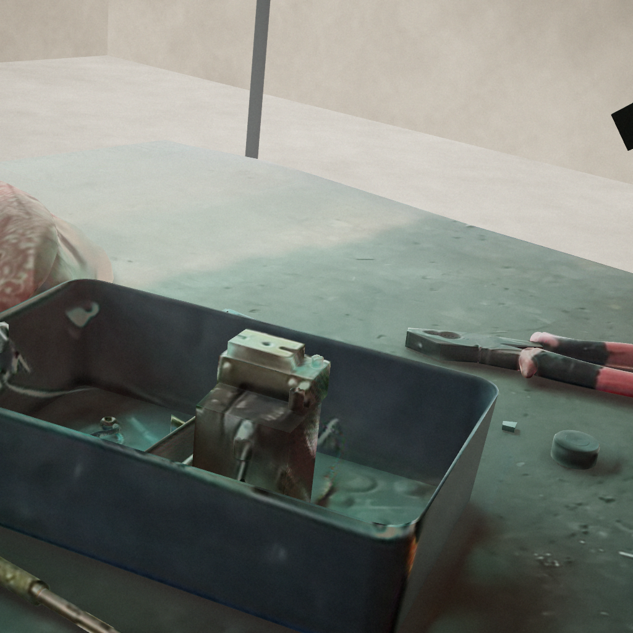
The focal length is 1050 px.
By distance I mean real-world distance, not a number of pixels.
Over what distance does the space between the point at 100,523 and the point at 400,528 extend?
0.121 m

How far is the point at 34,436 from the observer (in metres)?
0.396

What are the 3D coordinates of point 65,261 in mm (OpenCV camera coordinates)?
(-155, -34, 646)

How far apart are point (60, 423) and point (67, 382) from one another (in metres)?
0.039

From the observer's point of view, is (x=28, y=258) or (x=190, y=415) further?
(x=28, y=258)

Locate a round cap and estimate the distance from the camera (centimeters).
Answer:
(567,445), 51.9 centimeters

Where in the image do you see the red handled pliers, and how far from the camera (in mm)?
(543, 347), 642 mm

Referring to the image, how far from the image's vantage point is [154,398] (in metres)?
0.536

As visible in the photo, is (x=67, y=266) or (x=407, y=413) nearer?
(x=407, y=413)

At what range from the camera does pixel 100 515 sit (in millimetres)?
398

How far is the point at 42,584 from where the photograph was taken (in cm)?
38.1

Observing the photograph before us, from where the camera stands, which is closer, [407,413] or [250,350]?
[250,350]

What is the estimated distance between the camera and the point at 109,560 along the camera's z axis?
1.332 ft

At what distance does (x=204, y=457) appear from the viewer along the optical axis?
1.360 feet

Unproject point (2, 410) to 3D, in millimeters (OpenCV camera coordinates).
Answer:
(-119, 36, 397)

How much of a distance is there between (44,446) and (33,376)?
4.85 inches

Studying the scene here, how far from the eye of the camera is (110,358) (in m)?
0.541

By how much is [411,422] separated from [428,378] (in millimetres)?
24

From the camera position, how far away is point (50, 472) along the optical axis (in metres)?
0.400
